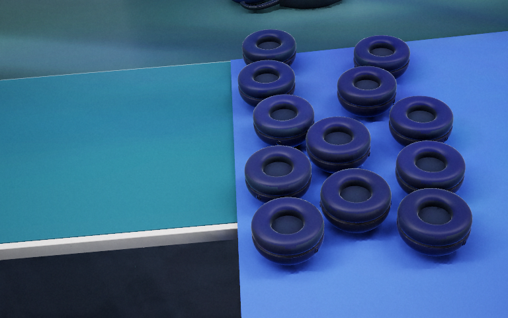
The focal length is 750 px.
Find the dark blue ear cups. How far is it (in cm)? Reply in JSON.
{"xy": [278, 234], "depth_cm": 81.0}
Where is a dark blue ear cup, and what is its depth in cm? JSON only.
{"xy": [362, 205], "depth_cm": 83.6}
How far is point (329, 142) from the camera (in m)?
0.944
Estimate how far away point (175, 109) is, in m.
1.084
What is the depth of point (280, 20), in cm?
127.3
